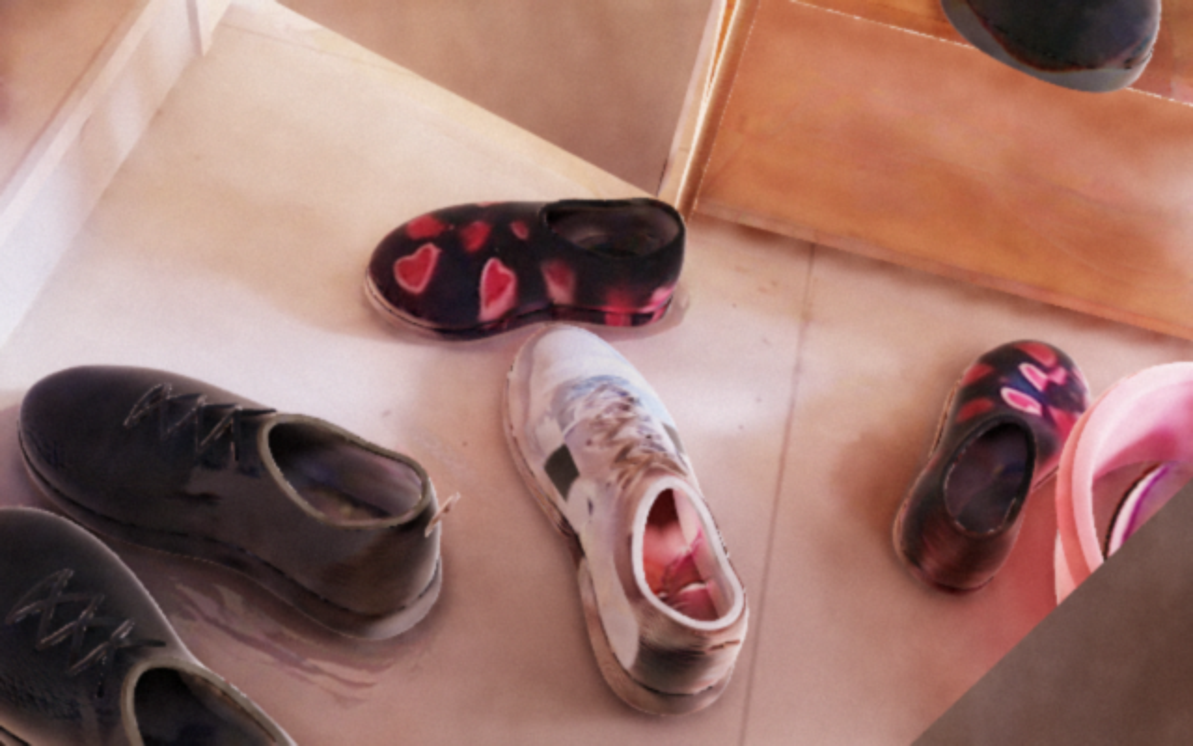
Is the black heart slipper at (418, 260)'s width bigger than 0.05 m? Yes
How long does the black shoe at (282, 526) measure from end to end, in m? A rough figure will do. 0.25 m
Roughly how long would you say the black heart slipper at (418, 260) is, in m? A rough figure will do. 0.20 m
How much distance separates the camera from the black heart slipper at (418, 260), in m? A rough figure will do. 0.79 m
